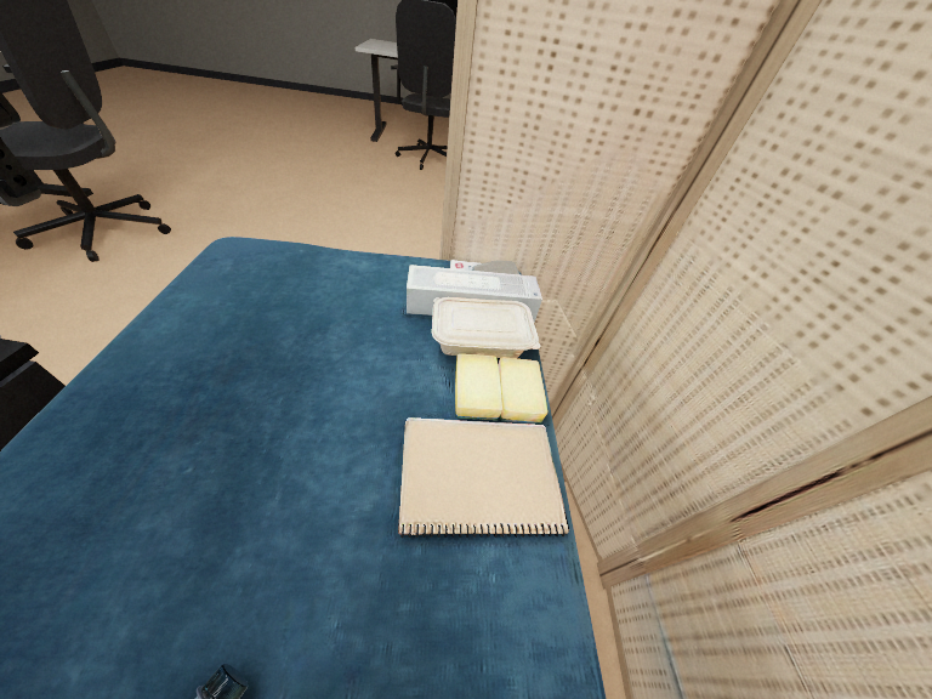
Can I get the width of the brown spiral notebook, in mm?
I'd put it at 147 mm.
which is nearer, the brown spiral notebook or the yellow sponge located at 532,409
The brown spiral notebook, by the look of it.
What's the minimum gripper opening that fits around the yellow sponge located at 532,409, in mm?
I'd estimate 70 mm.
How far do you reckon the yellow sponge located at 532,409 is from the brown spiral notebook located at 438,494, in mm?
The distance is about 182 mm.
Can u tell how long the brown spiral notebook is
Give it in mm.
It measures roughly 207 mm.
